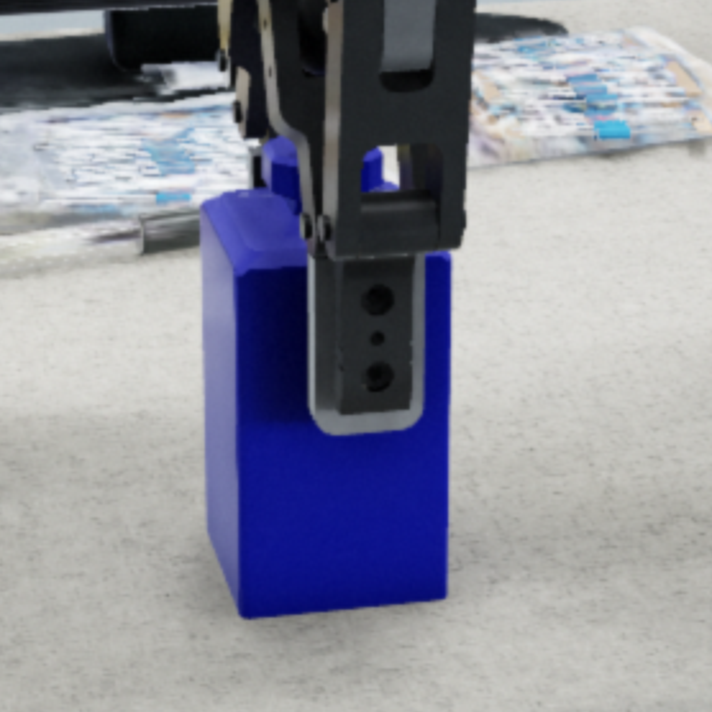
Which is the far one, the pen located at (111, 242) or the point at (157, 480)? pen located at (111, 242)
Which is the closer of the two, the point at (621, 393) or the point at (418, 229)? point at (418, 229)
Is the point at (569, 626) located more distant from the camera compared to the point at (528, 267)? no
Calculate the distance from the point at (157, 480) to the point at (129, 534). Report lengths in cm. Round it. 3
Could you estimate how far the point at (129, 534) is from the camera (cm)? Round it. 63
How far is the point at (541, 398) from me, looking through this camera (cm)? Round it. 70
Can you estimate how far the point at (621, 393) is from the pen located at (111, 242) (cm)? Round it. 16
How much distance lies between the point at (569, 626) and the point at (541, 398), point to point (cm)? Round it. 12
